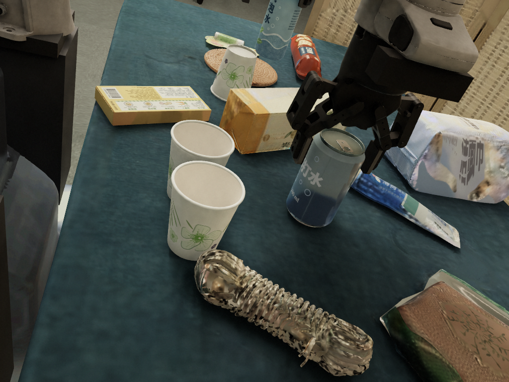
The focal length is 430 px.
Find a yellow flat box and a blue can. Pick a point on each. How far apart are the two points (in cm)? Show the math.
Yellow flat box: pixel (181, 107), depth ≈ 64.1 cm
Blue can: pixel (316, 207), depth ≈ 51.7 cm
Gap in the image plane ≈ 23.4 cm
Depth gap = 64.1 - 51.7 = 12.4 cm
Total distance = sqrt(gap in the image plane^2 + depth gap^2) = sqrt(23.4^2 + 12.4^2) = 26.5 cm
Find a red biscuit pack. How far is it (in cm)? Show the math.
Position in the image: (300, 46)
Edge pixels: (293, 59), (317, 54)
Size in the image = sqrt((317 - 293)^2 + (59 - 54)^2) = 25 px
True size ≈ 5.5 cm
Depth = focal length * true size / size in the image = 430 * 5.5 / 25 = 94.6 cm
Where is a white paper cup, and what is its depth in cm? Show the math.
Position in the image: (205, 195)
Edge pixels: (170, 209), (234, 212)
Size in the image = sqrt((234 - 170)^2 + (212 - 209)^2) = 64 px
True size ≈ 6.3 cm
Depth = focal length * true size / size in the image = 430 * 6.3 / 64 = 42.3 cm
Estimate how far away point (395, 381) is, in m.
0.400
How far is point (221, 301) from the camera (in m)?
0.388
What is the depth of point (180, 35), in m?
0.939
